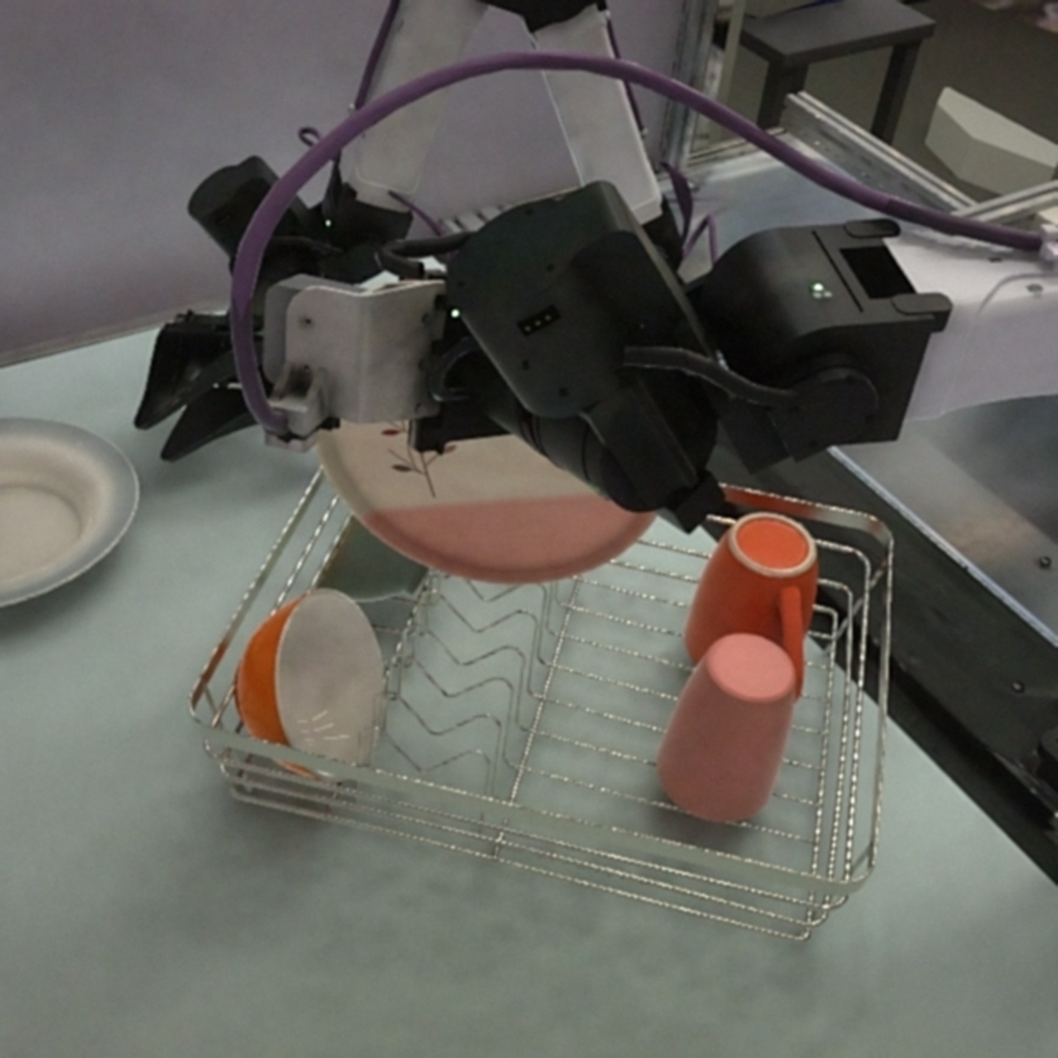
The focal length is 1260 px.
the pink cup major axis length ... 4.8 inches
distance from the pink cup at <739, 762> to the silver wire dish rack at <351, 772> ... 9.1 inches
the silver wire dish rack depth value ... 27.9 inches
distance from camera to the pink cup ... 29.8 inches
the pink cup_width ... 2.8 inches
